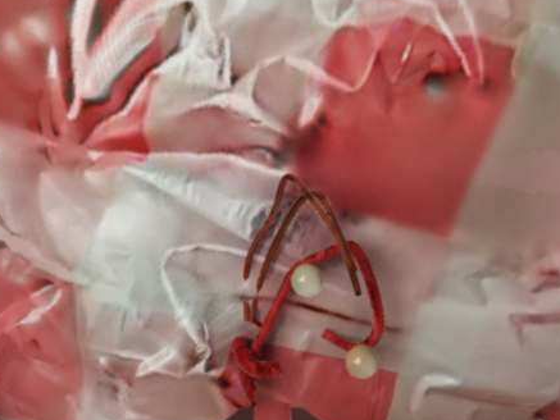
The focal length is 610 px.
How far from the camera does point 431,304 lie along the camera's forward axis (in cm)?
20.4

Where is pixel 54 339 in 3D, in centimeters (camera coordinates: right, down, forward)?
(-7.7, 4.5, 20.8)

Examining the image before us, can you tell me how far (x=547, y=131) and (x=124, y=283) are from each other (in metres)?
0.144

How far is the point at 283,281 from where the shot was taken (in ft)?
0.656

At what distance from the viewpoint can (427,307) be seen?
0.204 meters

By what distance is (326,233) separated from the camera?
200 mm

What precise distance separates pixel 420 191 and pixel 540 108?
43 millimetres

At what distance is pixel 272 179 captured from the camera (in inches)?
7.68

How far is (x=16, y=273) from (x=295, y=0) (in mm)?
128

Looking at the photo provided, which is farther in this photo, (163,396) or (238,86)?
(163,396)

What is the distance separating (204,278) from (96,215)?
42 millimetres

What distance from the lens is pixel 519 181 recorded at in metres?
0.193

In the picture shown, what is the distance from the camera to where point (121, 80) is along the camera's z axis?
0.604 ft

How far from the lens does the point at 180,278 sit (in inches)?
7.97

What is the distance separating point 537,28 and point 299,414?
132 millimetres

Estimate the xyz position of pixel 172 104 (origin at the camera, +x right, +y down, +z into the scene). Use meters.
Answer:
(-0.033, -0.032, 0.187)

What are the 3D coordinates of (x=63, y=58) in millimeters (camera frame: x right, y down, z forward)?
(-66, -46, 185)

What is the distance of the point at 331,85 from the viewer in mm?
185

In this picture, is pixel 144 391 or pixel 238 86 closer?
pixel 238 86

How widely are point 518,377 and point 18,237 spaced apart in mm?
174
